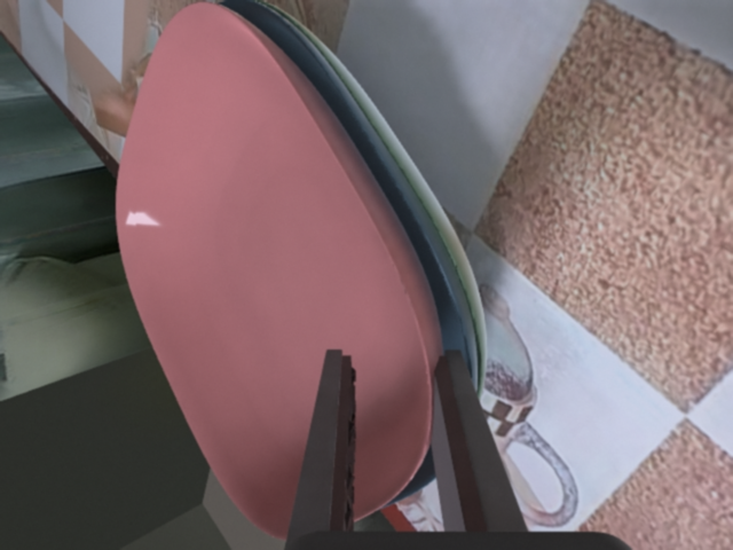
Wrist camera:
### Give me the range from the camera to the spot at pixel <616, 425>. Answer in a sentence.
As far as I can tell, the spot at pixel <616, 425> is 6 inches from the camera.

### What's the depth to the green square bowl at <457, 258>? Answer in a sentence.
The distance from the camera to the green square bowl at <457, 258> is 6 inches.

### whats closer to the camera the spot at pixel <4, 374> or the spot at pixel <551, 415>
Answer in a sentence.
Depth-wise, of the spot at pixel <4, 374> and the spot at pixel <551, 415>, the nearer is the spot at pixel <551, 415>.

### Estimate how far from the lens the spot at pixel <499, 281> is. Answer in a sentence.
Seen from the camera, the spot at pixel <499, 281> lies at a depth of 7 inches.

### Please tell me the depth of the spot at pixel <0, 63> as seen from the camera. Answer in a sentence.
The spot at pixel <0, 63> is at a depth of 33 inches.

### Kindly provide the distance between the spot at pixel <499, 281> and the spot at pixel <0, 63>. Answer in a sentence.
The vector from the spot at pixel <499, 281> to the spot at pixel <0, 63> has a length of 35 inches.

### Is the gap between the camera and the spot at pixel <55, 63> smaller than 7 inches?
No.

